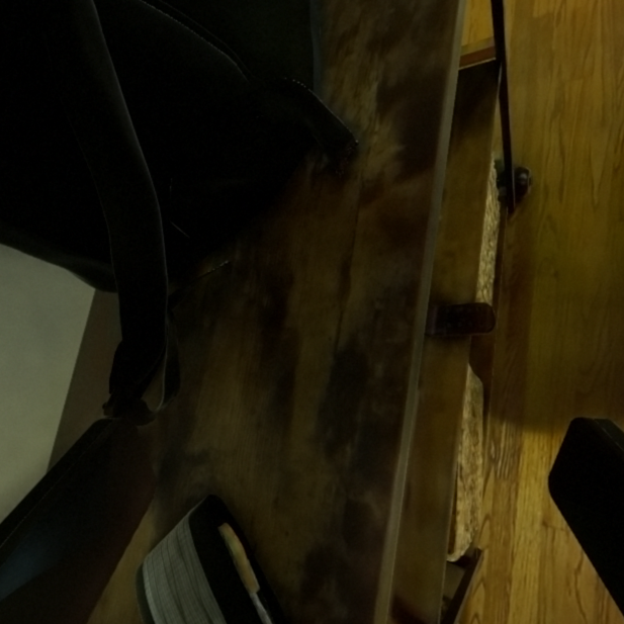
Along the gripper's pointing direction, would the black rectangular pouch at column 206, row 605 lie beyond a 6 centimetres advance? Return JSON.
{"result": false}
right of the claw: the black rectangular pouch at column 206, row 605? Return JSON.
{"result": false}
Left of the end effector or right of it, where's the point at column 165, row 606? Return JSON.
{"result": "left"}
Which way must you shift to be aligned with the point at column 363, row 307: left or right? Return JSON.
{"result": "right"}
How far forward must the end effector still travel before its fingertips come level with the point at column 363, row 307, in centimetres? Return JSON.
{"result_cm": 14.6}
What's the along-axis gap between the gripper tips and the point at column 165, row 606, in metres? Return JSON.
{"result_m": 0.050}
